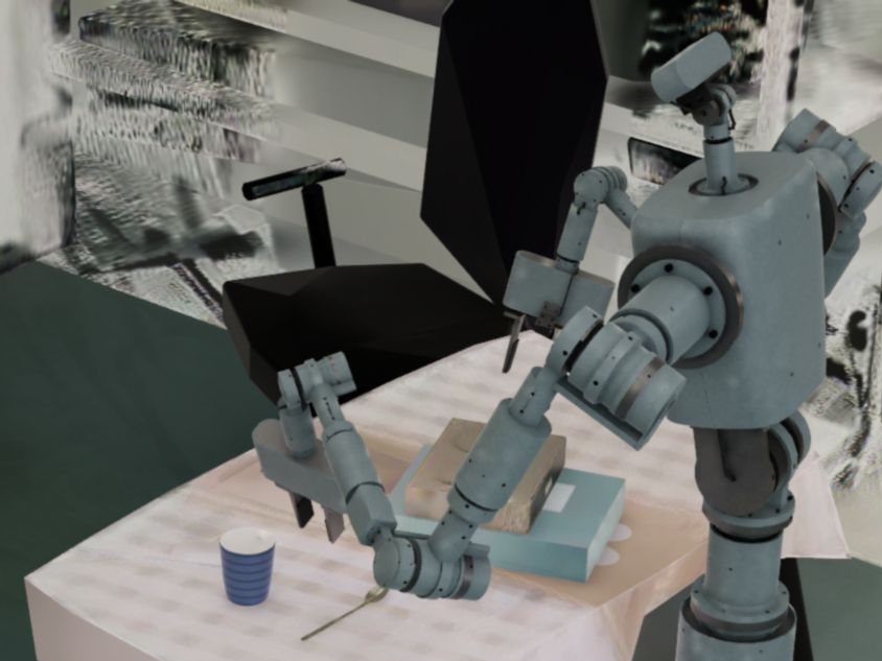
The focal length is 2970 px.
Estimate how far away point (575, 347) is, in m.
3.53
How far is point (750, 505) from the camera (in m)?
3.92
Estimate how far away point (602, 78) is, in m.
5.56
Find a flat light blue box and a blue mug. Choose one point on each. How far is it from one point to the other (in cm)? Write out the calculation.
Flat light blue box: at (596, 509), depth ≈ 439.7 cm
Blue mug: at (240, 577), depth ≈ 417.9 cm
Difference across the image ≈ 51.5 cm
Depth difference = 439.7 − 417.9 = 21.8 cm
Total distance = √(difference across the image² + depth difference²) = √(51.5² + 21.8²) = 55.9 cm
